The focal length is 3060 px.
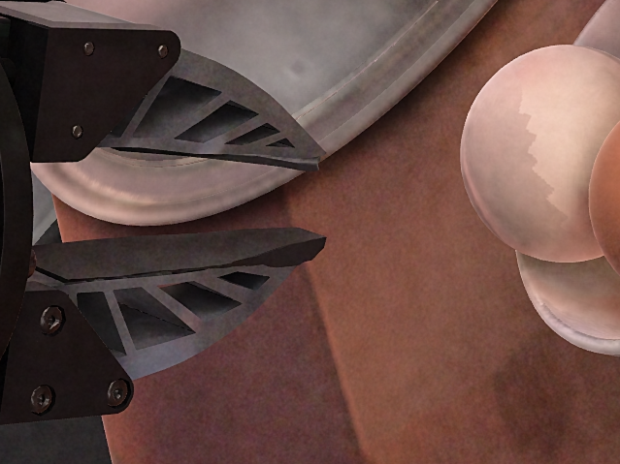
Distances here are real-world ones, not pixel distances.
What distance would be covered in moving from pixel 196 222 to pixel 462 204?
4.91 inches

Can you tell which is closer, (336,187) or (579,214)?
(579,214)

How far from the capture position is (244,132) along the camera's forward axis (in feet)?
1.93

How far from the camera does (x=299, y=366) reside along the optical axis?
0.81m

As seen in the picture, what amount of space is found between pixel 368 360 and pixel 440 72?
0.08m

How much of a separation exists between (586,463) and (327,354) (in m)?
0.12

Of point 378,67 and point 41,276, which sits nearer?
point 41,276

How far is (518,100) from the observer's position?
657mm

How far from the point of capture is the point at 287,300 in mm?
831

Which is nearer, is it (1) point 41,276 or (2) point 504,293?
(1) point 41,276

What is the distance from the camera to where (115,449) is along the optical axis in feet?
2.86

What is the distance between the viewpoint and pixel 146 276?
0.58 meters

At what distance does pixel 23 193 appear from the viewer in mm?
517

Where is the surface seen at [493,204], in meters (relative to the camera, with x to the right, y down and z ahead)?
(0.039, -0.006, 0.660)

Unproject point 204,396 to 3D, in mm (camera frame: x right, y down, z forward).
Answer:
(-29, 45, 845)

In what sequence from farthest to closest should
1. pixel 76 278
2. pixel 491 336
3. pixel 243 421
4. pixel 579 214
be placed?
pixel 243 421 → pixel 491 336 → pixel 579 214 → pixel 76 278

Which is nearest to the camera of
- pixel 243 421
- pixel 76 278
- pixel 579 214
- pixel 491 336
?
pixel 76 278

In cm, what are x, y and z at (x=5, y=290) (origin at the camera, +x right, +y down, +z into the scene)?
(-5.2, 1.0, 51.8)

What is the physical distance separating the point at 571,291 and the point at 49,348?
161 mm

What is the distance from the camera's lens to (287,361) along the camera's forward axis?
819mm

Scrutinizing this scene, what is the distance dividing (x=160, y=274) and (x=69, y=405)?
0.03m

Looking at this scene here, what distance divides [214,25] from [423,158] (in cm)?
8.3

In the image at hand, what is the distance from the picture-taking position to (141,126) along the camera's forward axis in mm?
577
